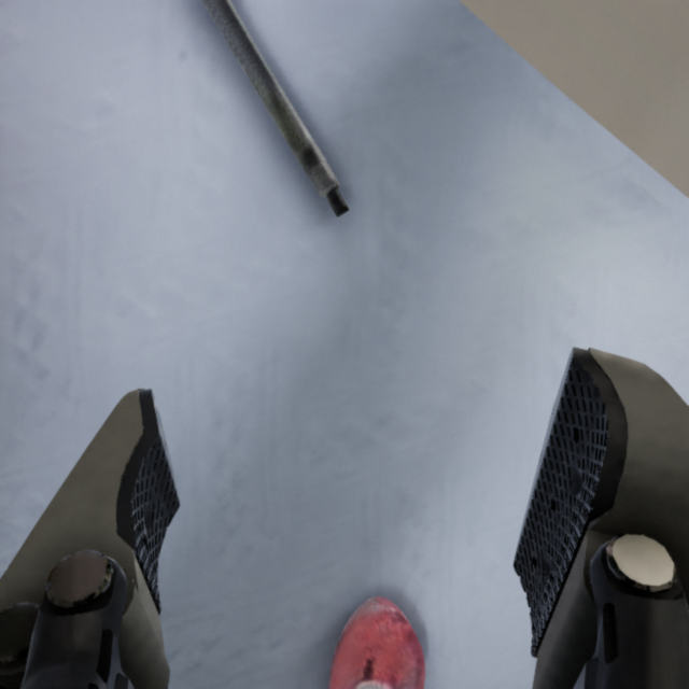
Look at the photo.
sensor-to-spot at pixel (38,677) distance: 6.7cm
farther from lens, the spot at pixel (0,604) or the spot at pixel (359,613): The spot at pixel (359,613)
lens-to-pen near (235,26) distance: 23.8cm
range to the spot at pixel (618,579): 7.3cm
